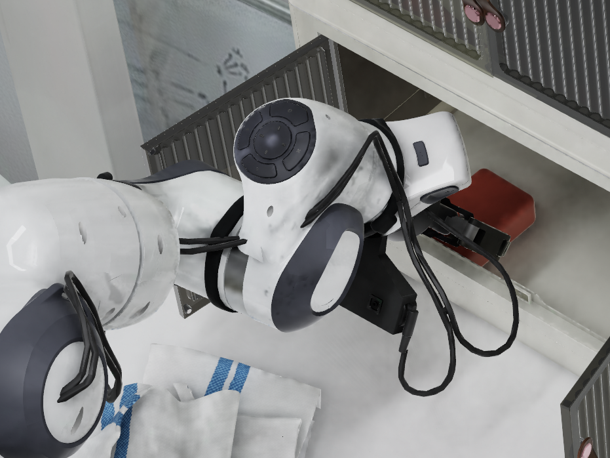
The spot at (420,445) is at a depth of 2.43 metres.
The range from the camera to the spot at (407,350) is 2.38 metres.
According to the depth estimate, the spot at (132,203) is 2.08 metres from the camera.
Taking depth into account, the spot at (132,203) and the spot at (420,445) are 0.45 metres apart.
